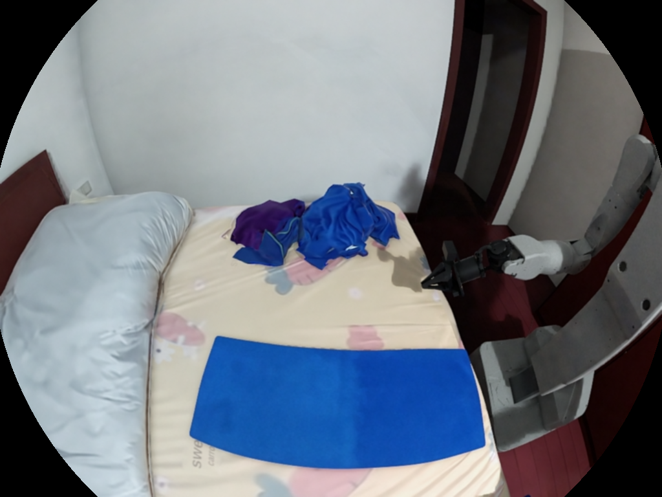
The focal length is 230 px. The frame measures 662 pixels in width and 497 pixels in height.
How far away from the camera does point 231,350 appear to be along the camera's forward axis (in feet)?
1.721

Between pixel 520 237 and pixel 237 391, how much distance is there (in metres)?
0.800

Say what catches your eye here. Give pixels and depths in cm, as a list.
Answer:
- blue towel (236, 389): 45.0 cm

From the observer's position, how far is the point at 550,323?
0.976 meters

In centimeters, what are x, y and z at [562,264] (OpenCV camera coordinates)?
(66.2, 4.5, 43.6)

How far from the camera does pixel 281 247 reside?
75.3 cm

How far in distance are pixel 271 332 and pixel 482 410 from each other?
601 mm

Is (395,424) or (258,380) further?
(258,380)

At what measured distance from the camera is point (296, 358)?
0.524m

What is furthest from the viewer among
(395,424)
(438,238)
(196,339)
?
(438,238)

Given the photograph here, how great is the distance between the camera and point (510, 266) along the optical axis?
0.433 meters

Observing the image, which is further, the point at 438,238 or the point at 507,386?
the point at 438,238

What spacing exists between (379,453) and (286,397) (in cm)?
24.3

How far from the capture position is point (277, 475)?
0.313m

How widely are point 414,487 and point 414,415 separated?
0.179 meters

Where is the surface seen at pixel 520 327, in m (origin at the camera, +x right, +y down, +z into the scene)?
(1.220, 0.509, 1.102)

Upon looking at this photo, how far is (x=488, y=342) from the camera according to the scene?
81.7 centimetres

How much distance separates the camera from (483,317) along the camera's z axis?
118.5cm
